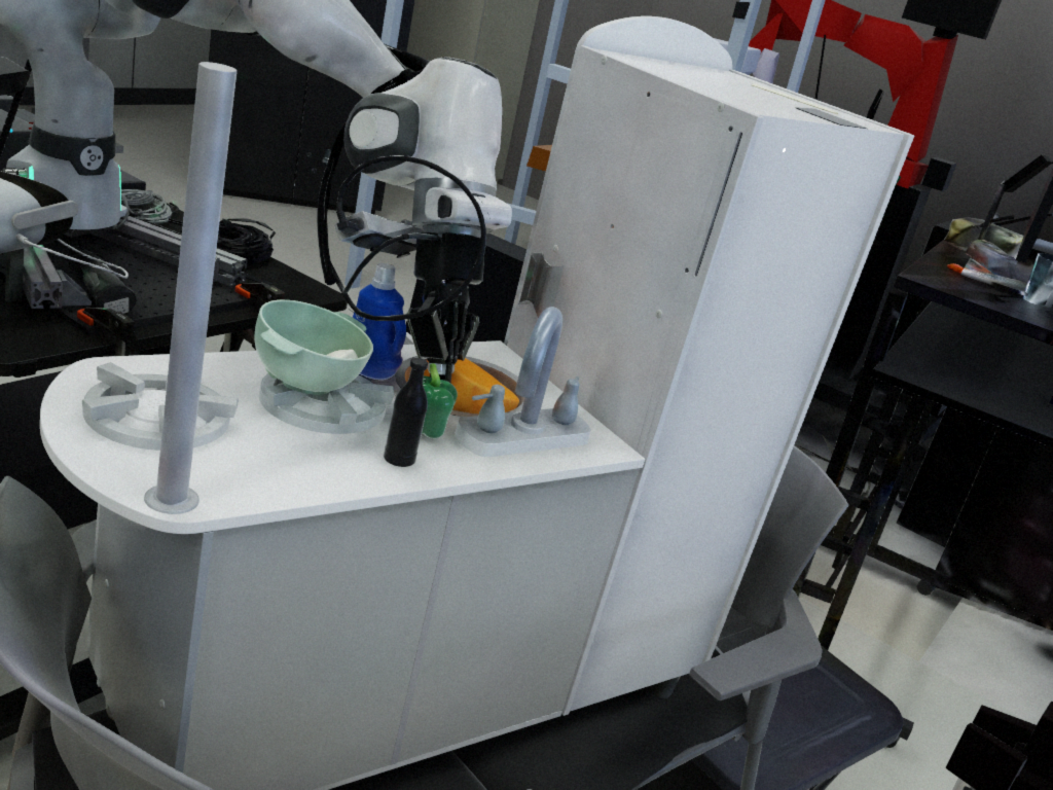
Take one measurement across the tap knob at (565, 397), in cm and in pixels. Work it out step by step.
Actual span ≈ 4.8 cm
Opposite edges: (564, 424), (566, 380)
Span in pixels = sqrt((566 - 564)^2 + (424 - 380)^2) = 44 px
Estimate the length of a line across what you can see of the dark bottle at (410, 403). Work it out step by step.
Actual span ≈ 10.9 cm
Opposite edges: (397, 465), (420, 358)
Span in pixels = sqrt((420 - 397)^2 + (465 - 358)^2) = 109 px
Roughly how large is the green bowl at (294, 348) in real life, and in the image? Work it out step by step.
Actual span ≈ 11.1 cm
Opposite edges: (255, 333), (365, 365)
Span in pixels = sqrt((365 - 255)^2 + (365 - 333)^2) = 115 px
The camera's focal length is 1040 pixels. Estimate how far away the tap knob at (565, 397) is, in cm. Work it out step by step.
Depth = focal length * actual span / span in pixels = 1040 * 4.8 / 44 = 113.5 cm
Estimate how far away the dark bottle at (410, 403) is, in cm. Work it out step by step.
Depth = focal length * actual span / span in pixels = 1040 * 10.9 / 109 = 104.0 cm
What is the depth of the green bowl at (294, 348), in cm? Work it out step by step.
Depth = focal length * actual span / span in pixels = 1040 * 11.1 / 115 = 100.4 cm
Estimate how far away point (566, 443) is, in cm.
112.1
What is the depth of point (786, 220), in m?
1.097
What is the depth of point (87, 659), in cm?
179.1
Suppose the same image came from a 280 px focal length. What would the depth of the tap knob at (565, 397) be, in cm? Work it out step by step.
Depth = focal length * actual span / span in pixels = 280 * 4.8 / 44 = 30.5 cm
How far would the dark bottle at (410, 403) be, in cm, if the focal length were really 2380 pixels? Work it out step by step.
Depth = focal length * actual span / span in pixels = 2380 * 10.9 / 109 = 238.0 cm
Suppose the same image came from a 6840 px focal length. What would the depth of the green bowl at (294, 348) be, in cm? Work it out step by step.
Depth = focal length * actual span / span in pixels = 6840 * 11.1 / 115 = 660.2 cm
